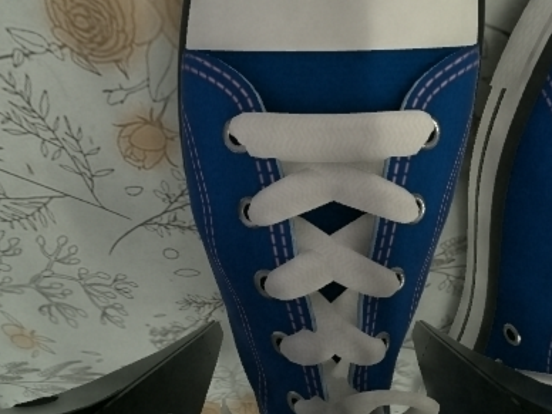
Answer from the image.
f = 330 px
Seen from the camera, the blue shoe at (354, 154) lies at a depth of 73 millimetres.
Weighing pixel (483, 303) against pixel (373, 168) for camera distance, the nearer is pixel (373, 168).
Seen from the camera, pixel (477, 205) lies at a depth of 109 millimetres.
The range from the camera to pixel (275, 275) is 79 millimetres.
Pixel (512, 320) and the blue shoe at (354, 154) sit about 88 millimetres from each other.
